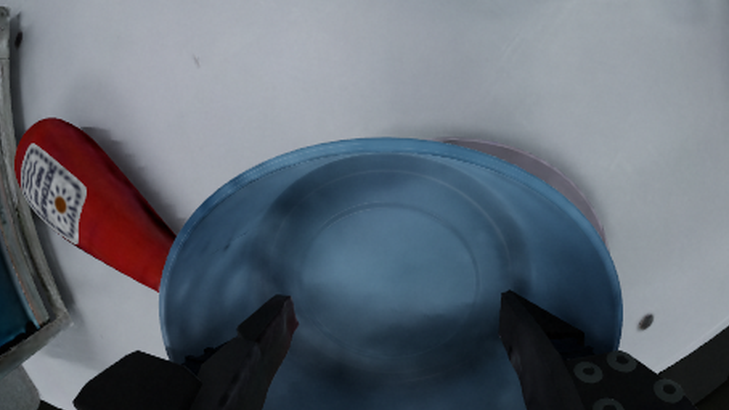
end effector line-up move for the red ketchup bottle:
left by 20 cm; up by 0 cm
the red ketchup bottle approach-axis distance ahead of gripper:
7 cm
